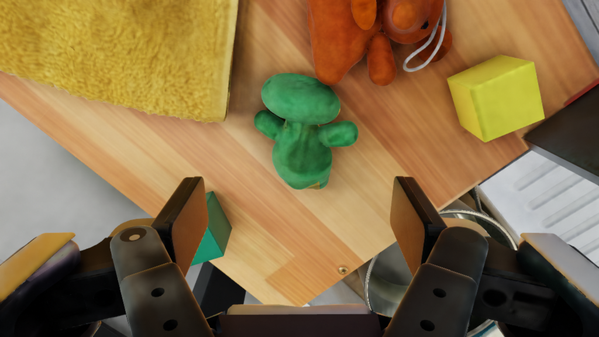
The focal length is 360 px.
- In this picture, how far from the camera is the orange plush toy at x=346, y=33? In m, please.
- Roughly 0.156 m from the viewpoint.
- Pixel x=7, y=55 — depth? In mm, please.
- Depth: 167 mm.
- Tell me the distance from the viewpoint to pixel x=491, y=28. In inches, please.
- Pixel x=491, y=28 sits about 7.2 in away.
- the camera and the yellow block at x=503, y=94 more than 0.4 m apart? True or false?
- false
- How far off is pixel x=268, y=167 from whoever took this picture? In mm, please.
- The camera is 213 mm from pixel x=268, y=167.
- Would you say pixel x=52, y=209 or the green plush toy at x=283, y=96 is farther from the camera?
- It would be pixel x=52, y=209.
